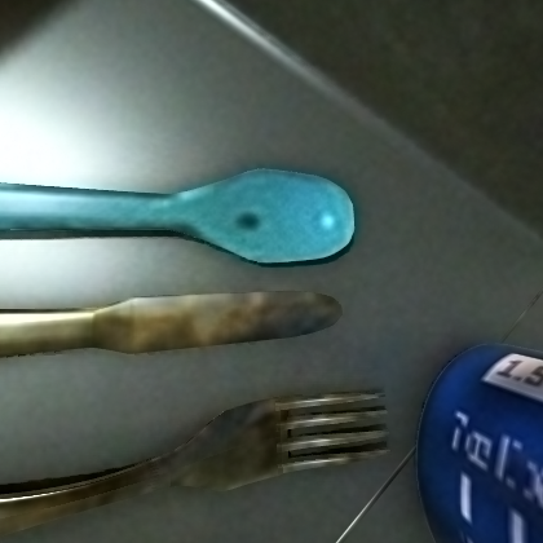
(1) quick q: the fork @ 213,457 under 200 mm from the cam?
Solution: Yes
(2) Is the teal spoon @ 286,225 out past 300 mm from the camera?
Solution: No
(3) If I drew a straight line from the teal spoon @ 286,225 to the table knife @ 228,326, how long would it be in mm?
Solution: 44
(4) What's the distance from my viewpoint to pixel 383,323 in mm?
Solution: 130
